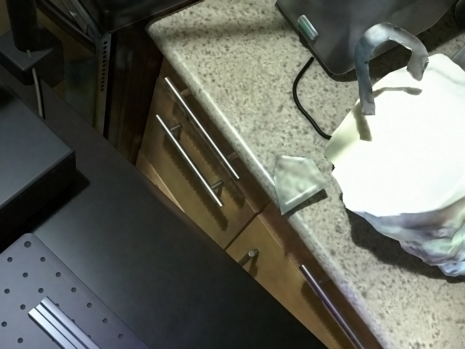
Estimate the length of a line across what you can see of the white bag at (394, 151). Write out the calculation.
Physical span: about 24.4 cm
Edge pixels: (394, 25), (394, 238)
Span in pixels = 238 - 25 = 213 px
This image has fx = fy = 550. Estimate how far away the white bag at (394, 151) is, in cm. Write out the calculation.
Depth = focal length * physical span / span in pixels = 550 * 24.4 / 213 = 63.0 cm
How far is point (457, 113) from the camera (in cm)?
66.3
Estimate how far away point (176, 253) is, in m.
0.690
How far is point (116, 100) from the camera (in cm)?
97.0
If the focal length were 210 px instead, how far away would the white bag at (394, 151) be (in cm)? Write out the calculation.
Depth = focal length * physical span / span in pixels = 210 * 24.4 / 213 = 24.1 cm
